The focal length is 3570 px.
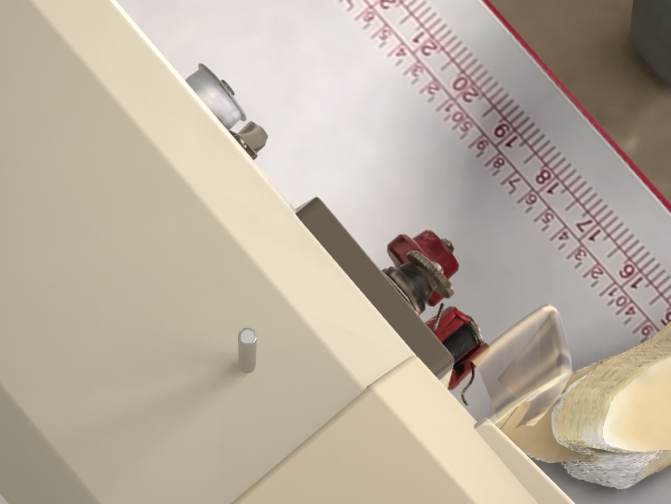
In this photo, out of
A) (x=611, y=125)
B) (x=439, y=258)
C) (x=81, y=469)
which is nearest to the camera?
(x=81, y=469)

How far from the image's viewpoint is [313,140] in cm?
144.6

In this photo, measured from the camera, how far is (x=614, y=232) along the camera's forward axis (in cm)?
143.3

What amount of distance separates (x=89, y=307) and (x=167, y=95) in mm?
67

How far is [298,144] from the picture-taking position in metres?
1.446

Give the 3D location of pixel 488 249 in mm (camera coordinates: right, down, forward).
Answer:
(61, -1, 1436)

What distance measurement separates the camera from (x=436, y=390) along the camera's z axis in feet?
3.287

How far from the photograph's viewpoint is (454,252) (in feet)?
4.712

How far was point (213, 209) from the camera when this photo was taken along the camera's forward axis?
1.003 metres

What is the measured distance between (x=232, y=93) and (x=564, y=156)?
1.208ft

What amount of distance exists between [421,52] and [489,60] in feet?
0.092

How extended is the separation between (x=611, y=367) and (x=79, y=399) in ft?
1.373

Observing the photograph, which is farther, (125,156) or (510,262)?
(510,262)

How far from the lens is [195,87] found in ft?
3.559

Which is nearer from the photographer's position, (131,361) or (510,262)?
(131,361)

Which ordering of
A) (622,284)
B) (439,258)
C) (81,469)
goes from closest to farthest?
(81,469) → (439,258) → (622,284)

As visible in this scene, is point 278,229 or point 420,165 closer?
point 278,229

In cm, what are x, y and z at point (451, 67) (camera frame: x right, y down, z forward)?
(4.7, -7.5, 144.6)

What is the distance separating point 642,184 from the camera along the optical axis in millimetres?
1435

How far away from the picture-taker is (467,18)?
1.449 m

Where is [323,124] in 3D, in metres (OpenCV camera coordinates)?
(-0.005, -0.052, 1.446)

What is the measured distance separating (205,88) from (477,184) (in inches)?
14.53
